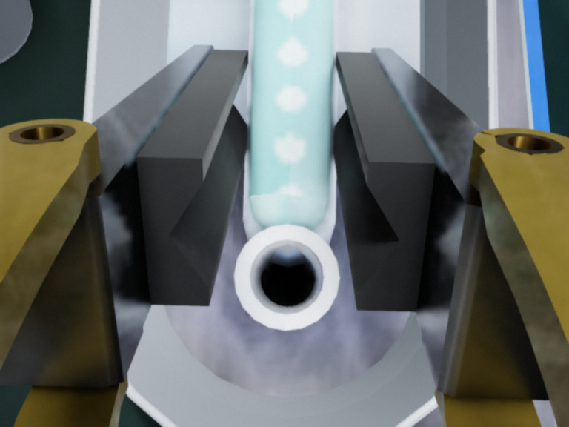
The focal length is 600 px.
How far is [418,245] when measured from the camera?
7.2 centimetres

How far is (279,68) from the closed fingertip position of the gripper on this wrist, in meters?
0.018

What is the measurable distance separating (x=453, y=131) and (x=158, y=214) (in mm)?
38

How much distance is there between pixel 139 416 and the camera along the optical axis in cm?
29.7

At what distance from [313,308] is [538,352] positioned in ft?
0.242

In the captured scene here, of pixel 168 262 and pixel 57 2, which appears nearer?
pixel 168 262

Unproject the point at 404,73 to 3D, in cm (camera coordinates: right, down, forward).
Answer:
(2.1, -2.5, 10.5)

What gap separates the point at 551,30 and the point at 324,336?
0.344m

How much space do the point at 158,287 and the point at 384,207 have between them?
0.098ft

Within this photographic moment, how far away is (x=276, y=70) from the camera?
0.113 m

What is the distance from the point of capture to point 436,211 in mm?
66

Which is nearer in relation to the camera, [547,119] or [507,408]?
[507,408]

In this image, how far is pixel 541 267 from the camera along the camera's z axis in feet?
0.116

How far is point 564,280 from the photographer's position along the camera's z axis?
3.4cm

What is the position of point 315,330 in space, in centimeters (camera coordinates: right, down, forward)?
(0.8, 2.9, 15.1)

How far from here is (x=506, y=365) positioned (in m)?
0.061

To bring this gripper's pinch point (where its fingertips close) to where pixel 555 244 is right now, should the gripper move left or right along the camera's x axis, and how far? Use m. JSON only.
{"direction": "right", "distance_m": 0.016}

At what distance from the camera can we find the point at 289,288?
152 millimetres

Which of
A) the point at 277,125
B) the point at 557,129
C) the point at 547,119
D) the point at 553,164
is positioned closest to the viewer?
the point at 553,164

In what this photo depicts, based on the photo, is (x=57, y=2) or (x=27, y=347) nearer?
(x=27, y=347)

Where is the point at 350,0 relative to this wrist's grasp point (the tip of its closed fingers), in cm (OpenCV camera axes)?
(1.6, -3.2, 3.1)

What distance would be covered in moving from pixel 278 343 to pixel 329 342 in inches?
0.51

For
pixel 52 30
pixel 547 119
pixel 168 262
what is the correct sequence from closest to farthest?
pixel 168 262 → pixel 547 119 → pixel 52 30

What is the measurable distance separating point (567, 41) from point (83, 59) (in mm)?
315

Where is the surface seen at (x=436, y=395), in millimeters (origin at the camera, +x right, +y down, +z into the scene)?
(18, 21, 69)

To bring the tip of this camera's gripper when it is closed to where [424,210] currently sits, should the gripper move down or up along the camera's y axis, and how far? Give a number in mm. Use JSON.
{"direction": "down", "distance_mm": 25}

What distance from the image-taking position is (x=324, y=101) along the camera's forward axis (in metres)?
0.113
